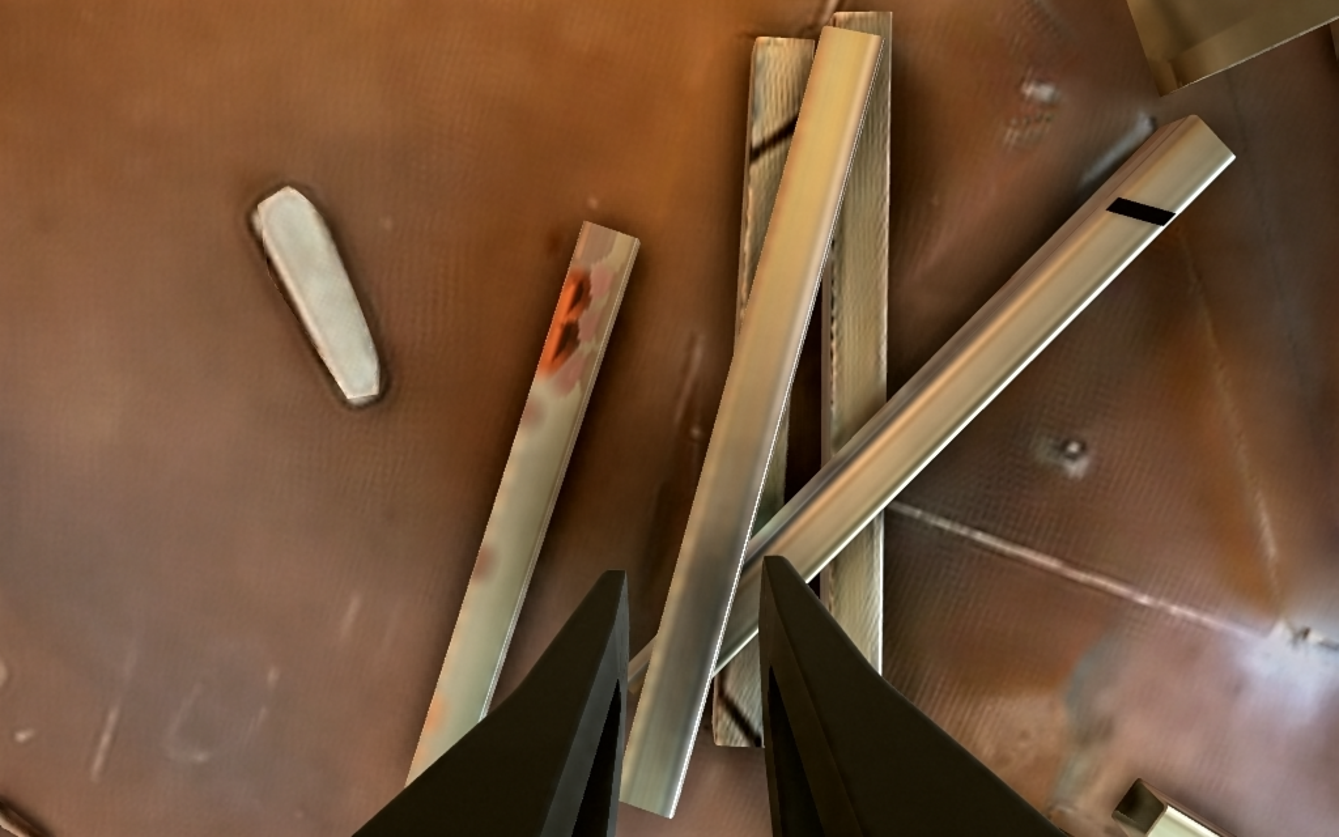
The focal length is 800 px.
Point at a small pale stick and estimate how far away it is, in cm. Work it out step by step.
Position in the image: (298, 279)
Opposite edges: (277, 192), (354, 397)
Apparent size = sqrt((354 - 277)^2 + (397 - 192)^2) = 219 px
Actual size ≈ 4.7 cm
Depth = focal length * actual size / apparent size = 800 * 4.7 / 219 = 17.2 cm
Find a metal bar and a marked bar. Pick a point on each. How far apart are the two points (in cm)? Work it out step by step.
Metal bar: at (551, 391), depth ≈ 16.9 cm
Marked bar: at (983, 361), depth ≈ 15.6 cm
Difference in the image plane ≈ 8.7 cm
Depth difference = 16.9 - 15.6 = 1.3 cm
Total distance = sqrt(difference in the image plane^2 + depth difference^2) = sqrt(8.7^2 + 1.3^2) = 8.8 cm
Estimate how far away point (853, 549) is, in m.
0.173
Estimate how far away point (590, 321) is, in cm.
16.7
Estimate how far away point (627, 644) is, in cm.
11.4
